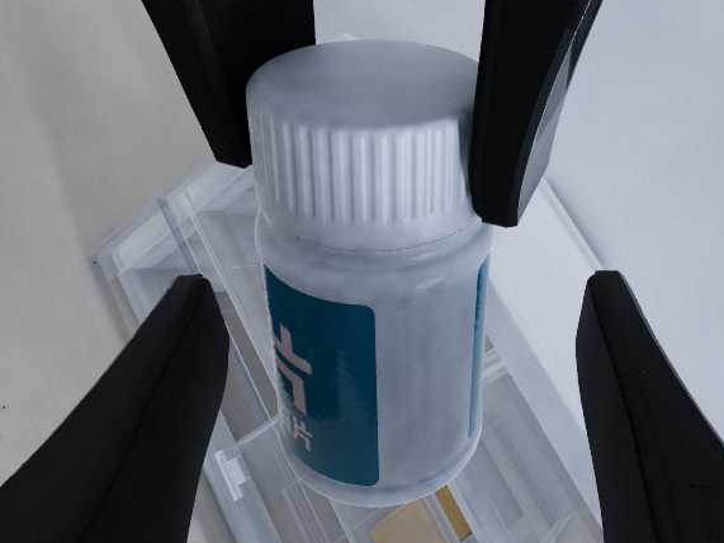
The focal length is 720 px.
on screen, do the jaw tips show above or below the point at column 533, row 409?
above
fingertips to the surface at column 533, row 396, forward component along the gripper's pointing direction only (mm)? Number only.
104
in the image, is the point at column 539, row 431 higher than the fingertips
no
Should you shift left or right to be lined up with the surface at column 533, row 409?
right
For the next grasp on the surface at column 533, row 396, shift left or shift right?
right
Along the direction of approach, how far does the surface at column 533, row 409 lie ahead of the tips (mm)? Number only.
100
